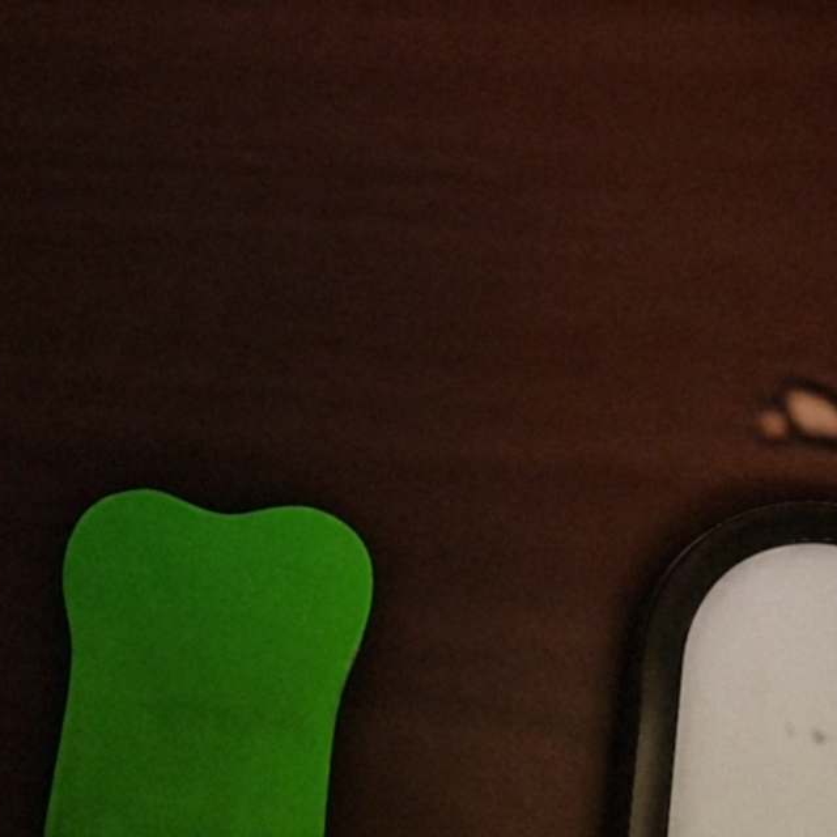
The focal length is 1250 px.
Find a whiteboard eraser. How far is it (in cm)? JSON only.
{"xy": [250, 602], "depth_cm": 15.7}
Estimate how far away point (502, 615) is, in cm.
17.5
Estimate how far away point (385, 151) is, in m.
0.20
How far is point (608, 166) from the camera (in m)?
0.20
